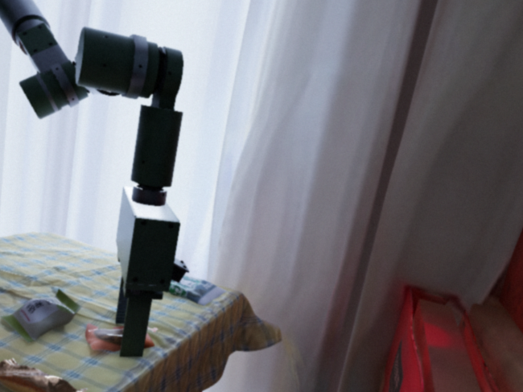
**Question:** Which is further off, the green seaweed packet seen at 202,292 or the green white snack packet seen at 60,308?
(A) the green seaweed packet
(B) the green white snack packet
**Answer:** A

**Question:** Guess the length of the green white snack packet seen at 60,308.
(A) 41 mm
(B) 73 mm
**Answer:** B

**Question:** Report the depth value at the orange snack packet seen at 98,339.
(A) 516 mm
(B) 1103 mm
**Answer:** A

